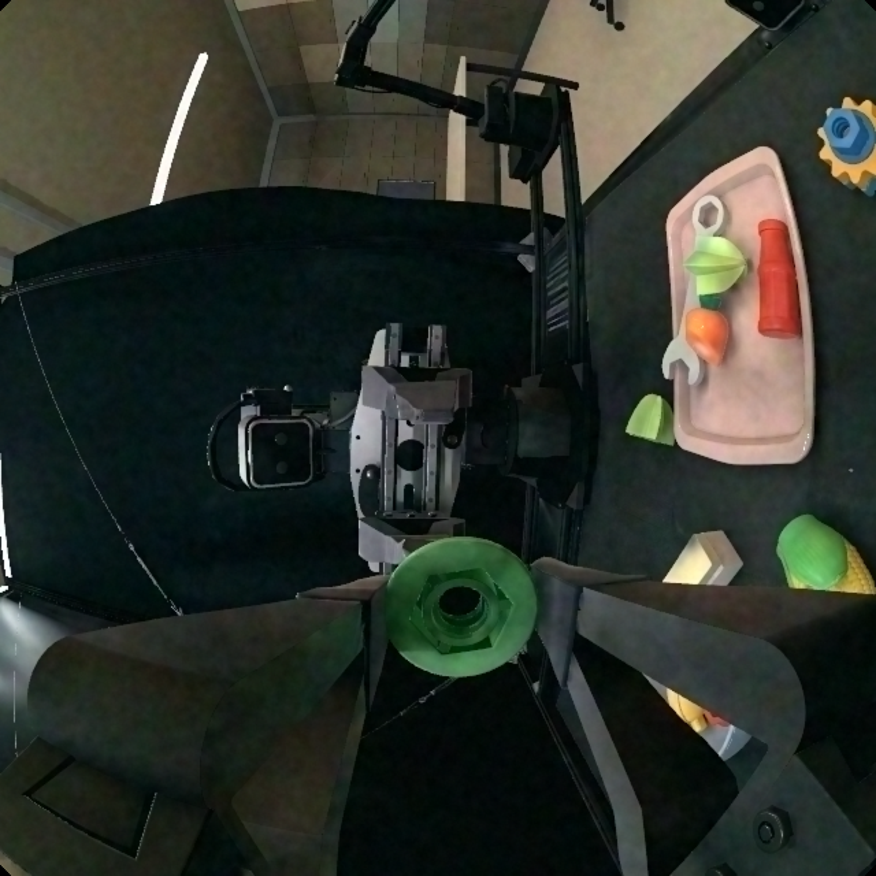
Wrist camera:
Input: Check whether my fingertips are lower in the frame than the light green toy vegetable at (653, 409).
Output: Yes.
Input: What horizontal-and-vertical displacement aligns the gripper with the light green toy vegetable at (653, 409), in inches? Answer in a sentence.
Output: You point straight at the light green toy vegetable at (653, 409) after moving 7.3 in to the right and 0.8 in up.
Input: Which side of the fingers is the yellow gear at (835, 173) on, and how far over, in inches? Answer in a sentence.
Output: The lateral move that lines the hand up with the yellow gear at (835, 173) is 8.3 in to the right.
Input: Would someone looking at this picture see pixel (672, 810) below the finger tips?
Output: Yes.
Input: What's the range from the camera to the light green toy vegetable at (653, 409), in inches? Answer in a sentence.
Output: The depth of the light green toy vegetable at (653, 409) is 13.4 in.
